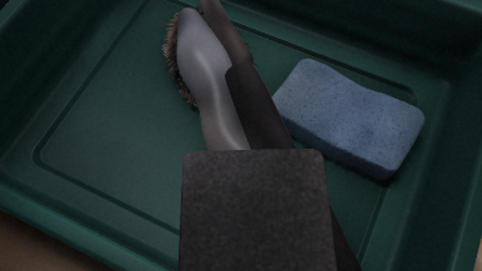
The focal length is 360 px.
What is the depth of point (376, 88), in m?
0.310
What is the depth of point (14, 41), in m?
0.260
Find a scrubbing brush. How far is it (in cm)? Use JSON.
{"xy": [240, 111], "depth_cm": 23.9}
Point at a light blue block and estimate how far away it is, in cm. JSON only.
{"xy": [337, 111], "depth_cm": 27.7}
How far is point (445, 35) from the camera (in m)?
0.279
